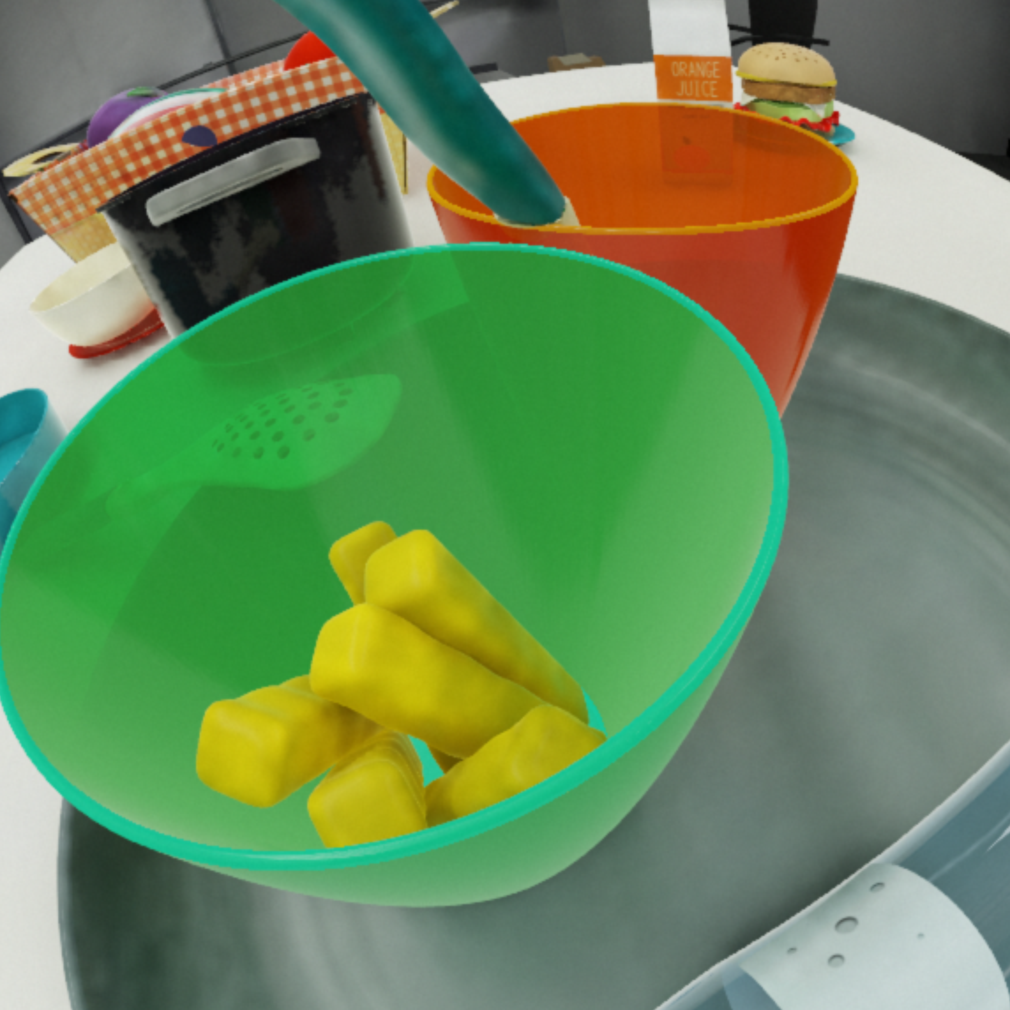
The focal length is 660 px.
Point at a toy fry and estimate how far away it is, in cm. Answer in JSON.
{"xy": [361, 648], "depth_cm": 7.4}
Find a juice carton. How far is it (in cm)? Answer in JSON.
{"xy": [698, 59], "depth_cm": 24.2}
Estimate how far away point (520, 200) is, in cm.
7.3
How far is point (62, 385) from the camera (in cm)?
29.2
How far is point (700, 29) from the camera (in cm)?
23.4
